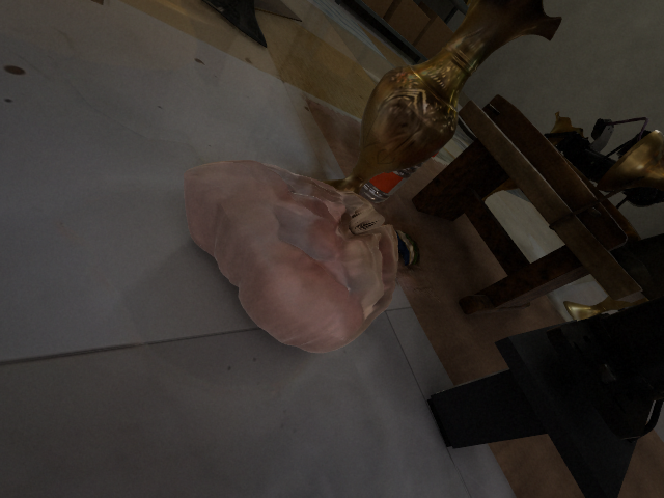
The distance from the camera to the wooden work stand seen at (488, 157) is 58.1 centimetres.
The z-distance from the camera to pixel (448, 361) is 41.4 centimetres.
The estimated depth of the brass vase seen at (427, 108) from the camera is 31.3 centimetres.
The nearer to the camera, of pixel (88, 490) and pixel (261, 466), is pixel (88, 490).
